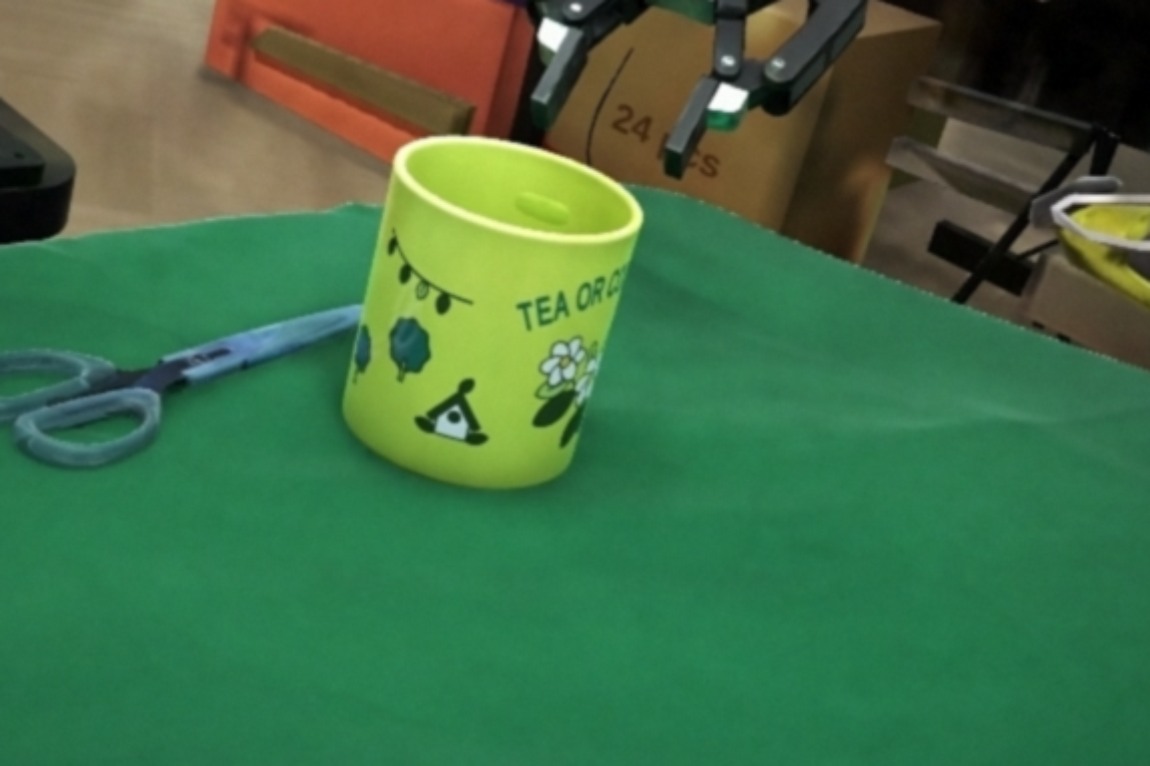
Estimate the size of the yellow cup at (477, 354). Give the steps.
Physical size ≈ 12.5 cm
Endpoints: (445, 483), (529, 146)
Apparent size = √((529 - 445)² + (483 - 146)²) = 347 px
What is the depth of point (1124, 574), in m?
0.627
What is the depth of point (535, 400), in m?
0.606
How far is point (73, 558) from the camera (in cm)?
52.3
